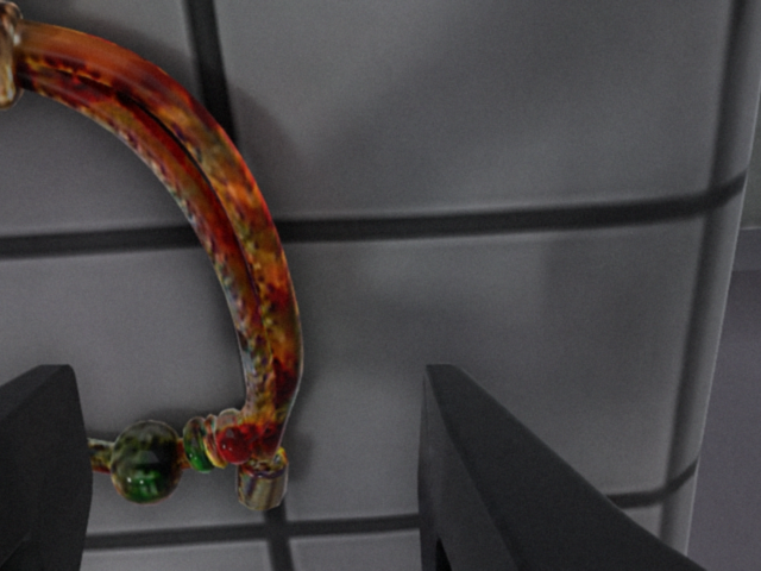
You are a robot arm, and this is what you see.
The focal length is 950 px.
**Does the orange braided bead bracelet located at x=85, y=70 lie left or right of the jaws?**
Left, as far as I can tell.

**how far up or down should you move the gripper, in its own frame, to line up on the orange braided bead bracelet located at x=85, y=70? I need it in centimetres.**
You'd move 2.8 centimetres up.

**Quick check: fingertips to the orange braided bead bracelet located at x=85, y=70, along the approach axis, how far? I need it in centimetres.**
1.2 centimetres more.

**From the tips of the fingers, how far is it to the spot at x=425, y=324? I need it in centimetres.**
approx 2.2 centimetres

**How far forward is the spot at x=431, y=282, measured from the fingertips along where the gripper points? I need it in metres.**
0.015 metres ahead.

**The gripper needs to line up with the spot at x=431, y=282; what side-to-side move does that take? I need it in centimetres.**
Around 1.7 centimetres right.

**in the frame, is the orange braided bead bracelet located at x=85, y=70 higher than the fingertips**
Yes.

